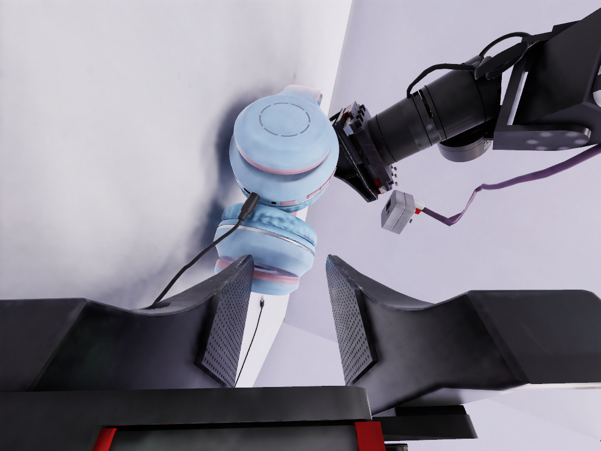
how far left or right do the fingers have to go to be in line with the point at <569, 161>
1: right 9 in 2: left 9 in
1
Which side would I find the black cable at <223, 236> on relative to my fingers, left or right?
1: left 2: right
1
if the hand moves 7 in straight ahead, does it still fall short of the point at <253, 34>
1: Yes 2: No
2
How far is the point at <183, 109> from where the fingertips are?
1: 4 in 2: 2 in
1
I need to line up with the point at <253, 34>. How far sideways?
1: right 1 in 2: left 1 in
2
0.99 in forward along the gripper axis — would that still leave it short of the black cable at <223, 236>?
1: Yes 2: No
2
